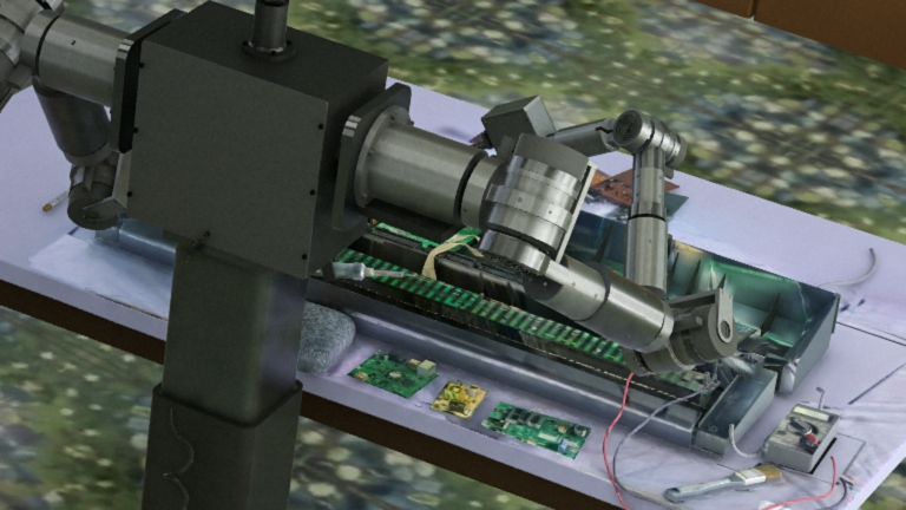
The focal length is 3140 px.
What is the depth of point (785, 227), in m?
5.086
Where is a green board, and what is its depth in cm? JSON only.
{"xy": [388, 367], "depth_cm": 450.7}
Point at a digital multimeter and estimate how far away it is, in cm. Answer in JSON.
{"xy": [799, 433], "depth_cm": 443.6}
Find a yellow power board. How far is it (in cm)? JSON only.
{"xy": [460, 394], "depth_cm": 445.3}
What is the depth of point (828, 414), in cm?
449.5
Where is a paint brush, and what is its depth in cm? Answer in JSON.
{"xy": [757, 475], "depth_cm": 436.2}
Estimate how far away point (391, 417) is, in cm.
444.2
